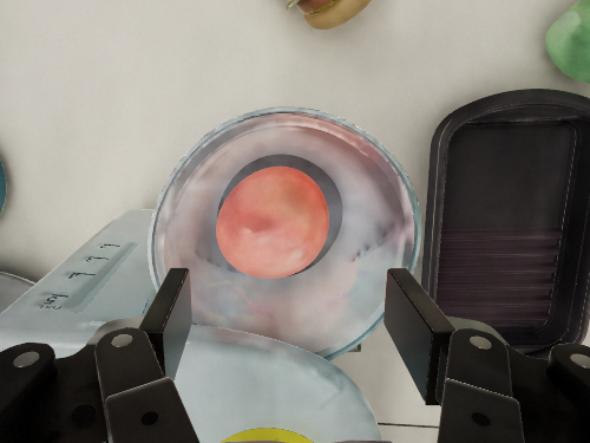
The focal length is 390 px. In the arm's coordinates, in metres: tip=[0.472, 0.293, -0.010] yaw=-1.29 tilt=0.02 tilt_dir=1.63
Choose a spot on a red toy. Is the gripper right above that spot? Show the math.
Red toy: pixel (276, 229)
Where the gripper would land: (283, 253)
Offset right in the picture ~ -0.003 m
Offset up in the picture ~ 0.011 m
Picture right, in the arm's axes = (cos(yaw), sin(yaw)) = (cos(-1.29), sin(-1.29)) = (0.277, -0.961)
Picture up, in the arm's axes = (-sin(yaw), cos(yaw)) = (0.961, 0.277)
Move = offset right * picture right + offset up * picture up = -0.003 * (0.277, -0.961) + 0.011 * (0.961, 0.277) = (0.010, 0.006) m
Goal = tip + move = (0.472, 0.293) + (0.010, 0.006) = (0.482, 0.299) m
Length of the move = sqrt(0.010**2 + 0.006**2) = 0.012 m
Lined up (within 0.02 m)? 0.012 < 0.02, so yes
